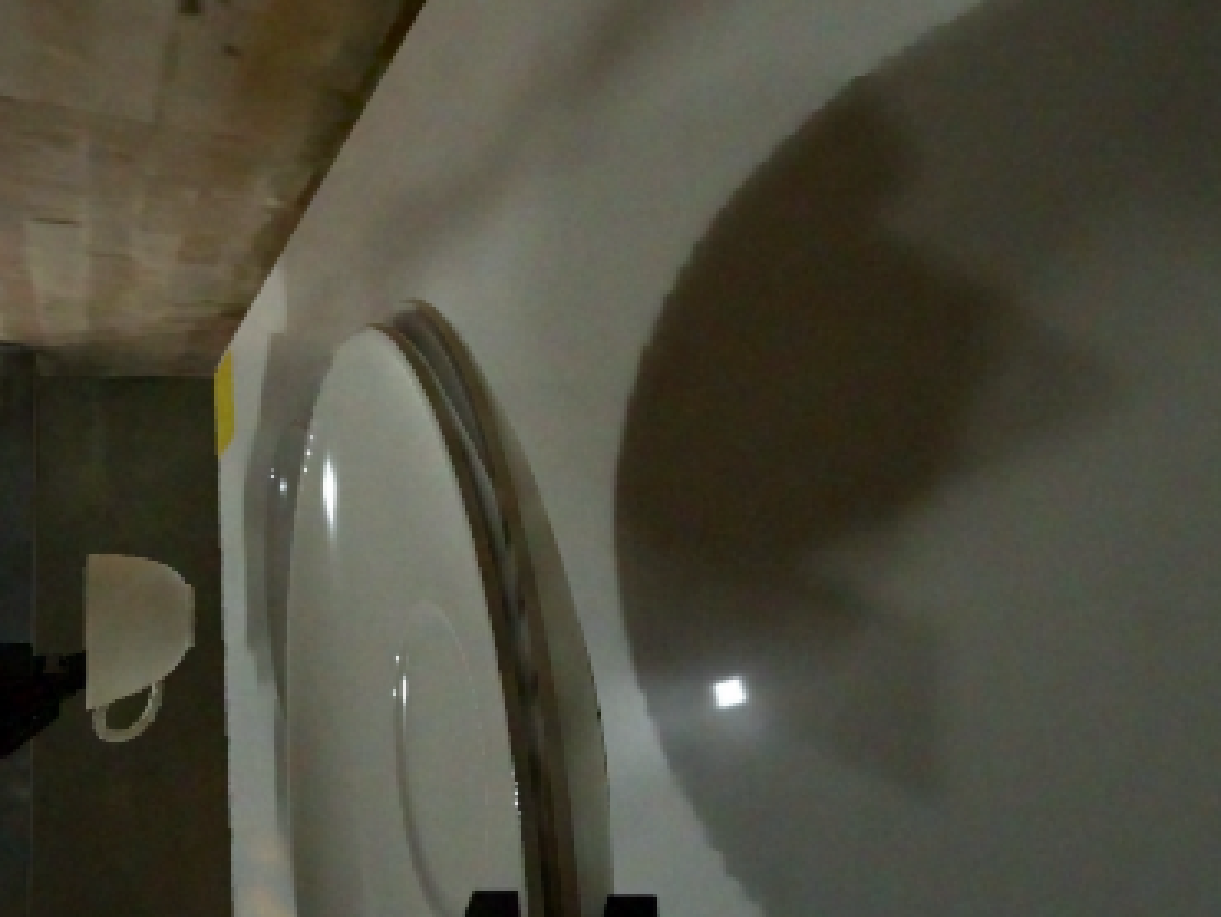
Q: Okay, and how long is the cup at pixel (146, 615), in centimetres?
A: Approx. 12.3 centimetres
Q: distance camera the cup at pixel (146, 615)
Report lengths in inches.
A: Approx. 20.6 inches
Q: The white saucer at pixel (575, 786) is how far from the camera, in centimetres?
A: Approx. 6.7 centimetres
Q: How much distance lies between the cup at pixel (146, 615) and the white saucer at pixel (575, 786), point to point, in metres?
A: Approx. 0.572 metres
